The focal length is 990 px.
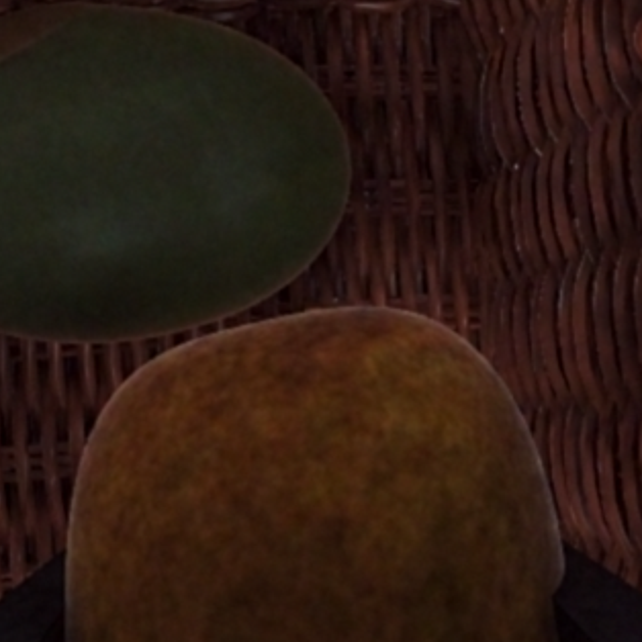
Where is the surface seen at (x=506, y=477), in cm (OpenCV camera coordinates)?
(1.8, 1.6, 9.9)

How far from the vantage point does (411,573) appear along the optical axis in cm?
9.1

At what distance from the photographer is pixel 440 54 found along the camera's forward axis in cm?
19.4

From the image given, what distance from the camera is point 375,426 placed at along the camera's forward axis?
94 mm

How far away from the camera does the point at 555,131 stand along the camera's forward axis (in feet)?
0.558

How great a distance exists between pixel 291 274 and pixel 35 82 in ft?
0.169

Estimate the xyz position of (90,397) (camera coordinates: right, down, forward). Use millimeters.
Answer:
(-45, 15, 192)

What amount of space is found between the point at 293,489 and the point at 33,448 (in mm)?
114

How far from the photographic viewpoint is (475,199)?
0.196m

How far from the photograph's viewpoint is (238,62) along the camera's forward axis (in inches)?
6.04

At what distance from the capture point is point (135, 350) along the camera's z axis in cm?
19.1

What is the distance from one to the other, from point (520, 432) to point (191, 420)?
0.114 feet

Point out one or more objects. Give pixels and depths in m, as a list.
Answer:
- green fruit [78, 205]: 0.142 m

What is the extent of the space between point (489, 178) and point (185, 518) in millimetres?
117

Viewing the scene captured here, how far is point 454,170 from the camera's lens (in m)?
0.204
